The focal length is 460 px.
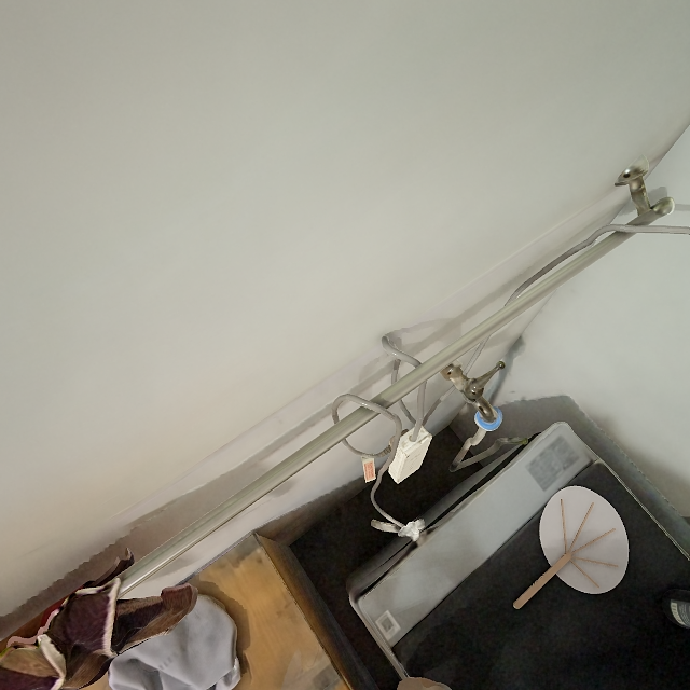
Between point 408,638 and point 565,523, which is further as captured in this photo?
point 565,523

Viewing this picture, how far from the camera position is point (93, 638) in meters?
0.366

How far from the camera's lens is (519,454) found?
100.5cm

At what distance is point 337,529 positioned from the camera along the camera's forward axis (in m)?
1.657

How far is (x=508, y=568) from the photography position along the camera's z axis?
0.820 metres

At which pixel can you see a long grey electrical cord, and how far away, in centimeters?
(515,294), 62.8 centimeters

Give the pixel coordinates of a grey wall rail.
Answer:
(223, 515)

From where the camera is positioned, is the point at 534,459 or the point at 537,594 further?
the point at 534,459

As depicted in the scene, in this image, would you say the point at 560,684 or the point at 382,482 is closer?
the point at 560,684

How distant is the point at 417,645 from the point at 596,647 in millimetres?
310

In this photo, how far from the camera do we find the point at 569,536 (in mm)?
844

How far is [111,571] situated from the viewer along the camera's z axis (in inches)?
15.19

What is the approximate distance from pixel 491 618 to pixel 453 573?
9.1cm

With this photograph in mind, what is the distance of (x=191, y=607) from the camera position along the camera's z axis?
1.766ft

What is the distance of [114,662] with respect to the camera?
2.395 feet

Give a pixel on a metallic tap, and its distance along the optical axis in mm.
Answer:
(467, 390), 688 mm

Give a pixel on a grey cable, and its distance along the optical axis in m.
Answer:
[356, 398], 0.430 m

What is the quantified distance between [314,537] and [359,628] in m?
0.322

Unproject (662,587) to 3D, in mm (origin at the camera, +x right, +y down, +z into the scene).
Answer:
(574, 438, 824)

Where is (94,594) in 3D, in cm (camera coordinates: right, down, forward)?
(-20.0, 19.9, 36.3)

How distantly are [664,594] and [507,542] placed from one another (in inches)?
11.25
